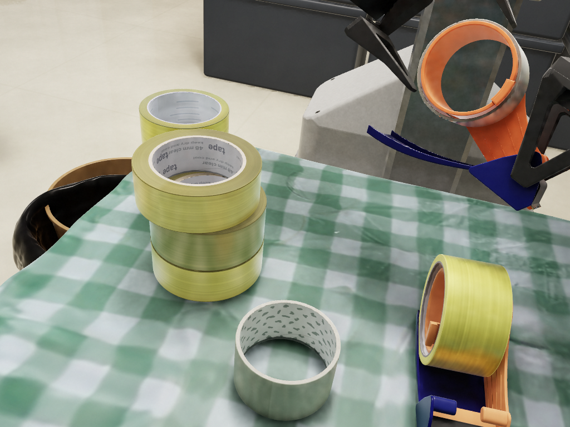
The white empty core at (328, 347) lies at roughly 42.5 cm from the camera.
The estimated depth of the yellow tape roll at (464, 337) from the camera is 38.9 cm.
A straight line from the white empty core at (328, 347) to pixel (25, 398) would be 23.6 cm long.
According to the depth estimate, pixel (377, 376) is 43.5 cm from the camera.
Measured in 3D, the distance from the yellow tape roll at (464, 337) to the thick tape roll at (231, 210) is 21.1 cm.
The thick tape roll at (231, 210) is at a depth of 43.3 cm.
